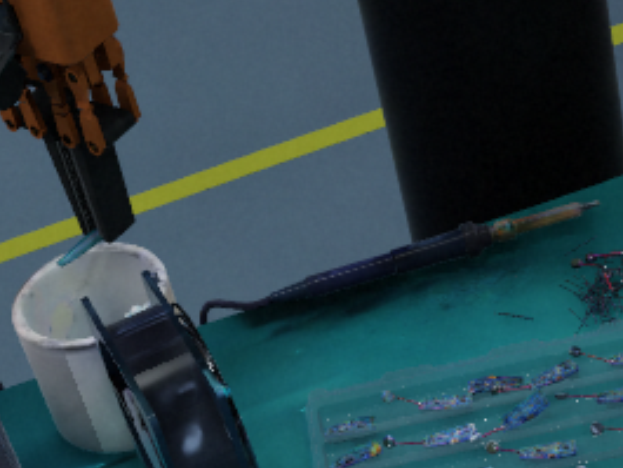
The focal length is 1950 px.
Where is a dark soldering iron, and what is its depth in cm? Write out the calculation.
Location: (424, 250)
Opposite edges: (289, 300), (584, 202)
Apparent span = sqrt((584 - 289)^2 + (300 - 202)^2) = 311 px
Actual span: about 17.6 cm
Depth = focal length * actual span / apparent span = 1950 * 17.6 / 311 = 110.4 cm
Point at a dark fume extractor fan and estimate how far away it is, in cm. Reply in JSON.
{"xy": [177, 455], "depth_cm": 93.4}
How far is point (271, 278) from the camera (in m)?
2.405
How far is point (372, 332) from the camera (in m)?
1.098
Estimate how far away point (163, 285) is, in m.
1.046
